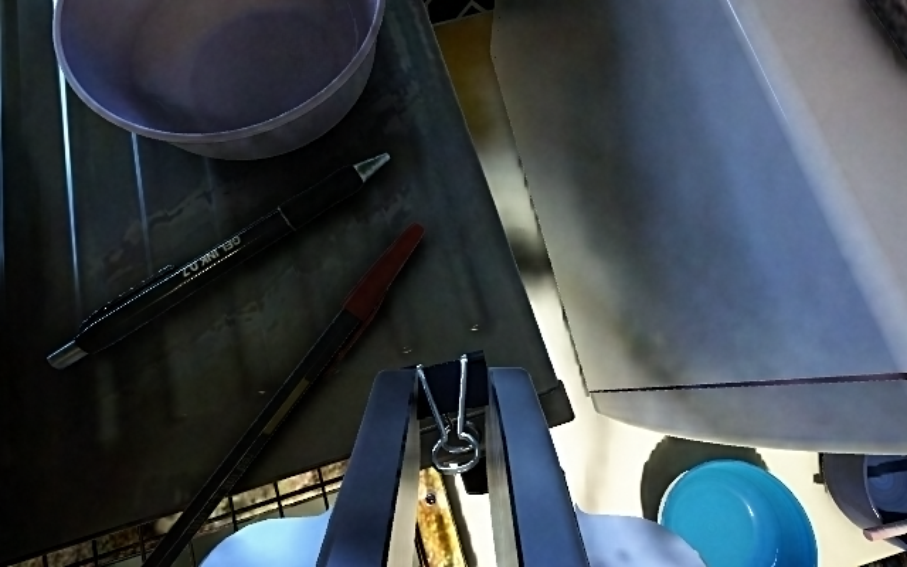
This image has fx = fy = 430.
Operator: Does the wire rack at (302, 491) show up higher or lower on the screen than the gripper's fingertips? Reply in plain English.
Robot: The wire rack at (302, 491) is lower in the photo.
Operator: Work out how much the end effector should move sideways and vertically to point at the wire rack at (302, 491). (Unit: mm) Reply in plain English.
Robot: Needs 89 mm left and 156 mm down to point at the wire rack at (302, 491).
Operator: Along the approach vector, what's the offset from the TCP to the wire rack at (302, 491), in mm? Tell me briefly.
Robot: 128 mm.
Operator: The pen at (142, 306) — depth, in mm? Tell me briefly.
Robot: Its depth is about 156 mm.
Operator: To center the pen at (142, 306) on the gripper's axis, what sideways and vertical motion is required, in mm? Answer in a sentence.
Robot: It's 114 mm left and 15 mm down in the gripper's frame.
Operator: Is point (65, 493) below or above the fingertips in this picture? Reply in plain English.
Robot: Point (65, 493) appears below the fingertips in the picture.
